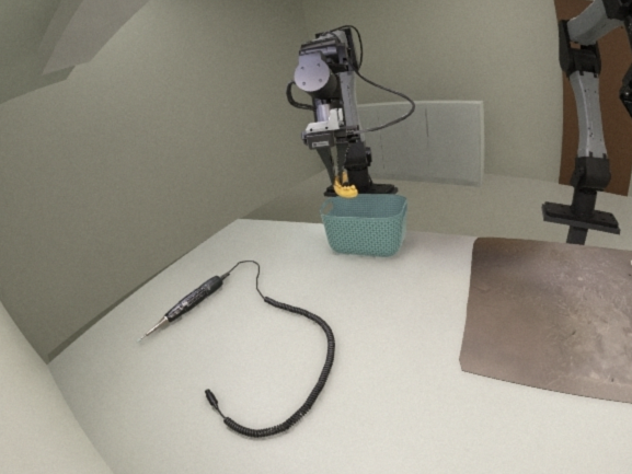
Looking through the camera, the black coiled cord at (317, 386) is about 32 centimetres away.
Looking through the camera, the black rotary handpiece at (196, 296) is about 51 centimetres away.
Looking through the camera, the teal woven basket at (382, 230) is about 51 centimetres away.
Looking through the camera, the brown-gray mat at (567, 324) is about 31 centimetres away.
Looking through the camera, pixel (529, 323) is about 33 centimetres away.
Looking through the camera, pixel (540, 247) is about 47 centimetres away.
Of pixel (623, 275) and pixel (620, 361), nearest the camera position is pixel (620, 361).
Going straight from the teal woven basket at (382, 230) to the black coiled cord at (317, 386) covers 29 centimetres.
